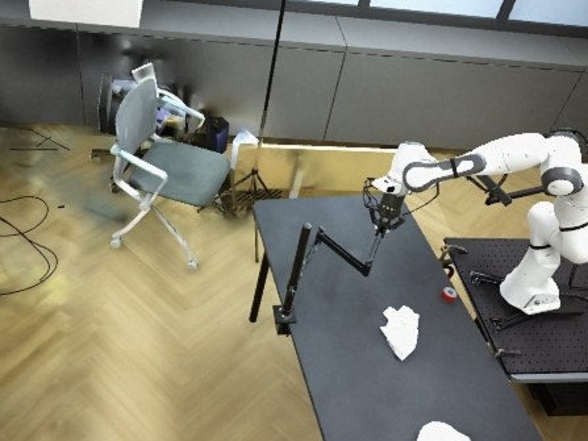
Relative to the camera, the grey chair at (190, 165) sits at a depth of 3.05m.
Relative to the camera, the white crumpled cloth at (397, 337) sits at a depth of 2.05m.
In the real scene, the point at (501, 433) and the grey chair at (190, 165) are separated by 1.92m, point to point.
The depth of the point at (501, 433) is 1.89m.
